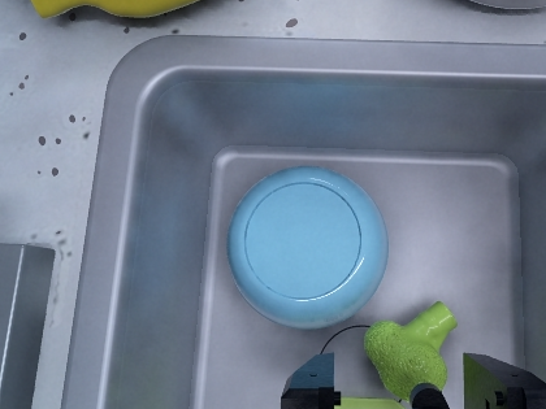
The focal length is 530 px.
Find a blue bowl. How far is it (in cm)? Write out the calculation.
Position in the image: (311, 216)
Edges: (307, 166), (307, 329)
Span in pixels = 329 - 166 = 163 px
Physical span ≈ 7.1 cm
Distance = focal length × physical span / span in pixels = 530 × 7.1 / 163 = 23.1 cm
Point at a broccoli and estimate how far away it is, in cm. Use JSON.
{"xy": [389, 347], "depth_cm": 21.7}
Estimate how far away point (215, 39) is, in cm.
19.6
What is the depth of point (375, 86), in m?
0.20
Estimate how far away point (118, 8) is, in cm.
18.3
